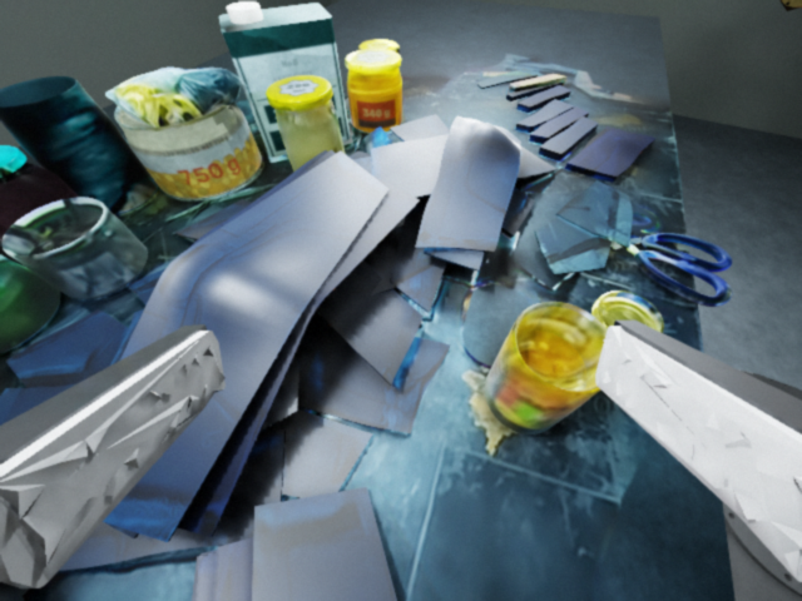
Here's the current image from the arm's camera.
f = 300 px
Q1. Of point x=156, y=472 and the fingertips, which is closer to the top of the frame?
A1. the fingertips

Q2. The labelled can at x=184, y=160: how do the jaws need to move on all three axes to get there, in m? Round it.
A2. 0.27 left, then 0.07 up, then 0.35 forward

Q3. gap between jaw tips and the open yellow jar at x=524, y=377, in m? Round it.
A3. 0.14

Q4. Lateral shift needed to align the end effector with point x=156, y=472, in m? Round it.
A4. 0.14 left

